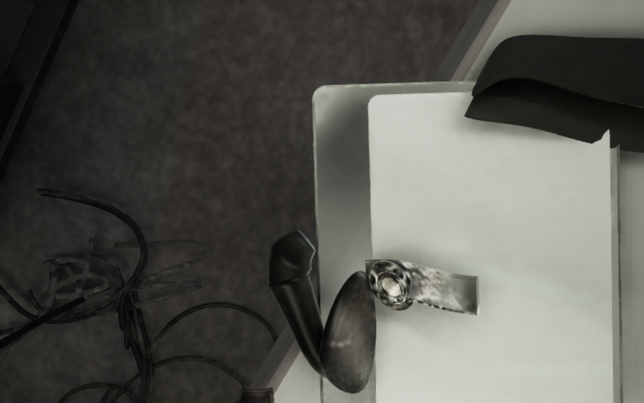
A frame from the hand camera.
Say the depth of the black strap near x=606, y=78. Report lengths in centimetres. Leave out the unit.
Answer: 14.4
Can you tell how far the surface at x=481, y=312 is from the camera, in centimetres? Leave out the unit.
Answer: 15.2
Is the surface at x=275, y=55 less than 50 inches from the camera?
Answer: yep
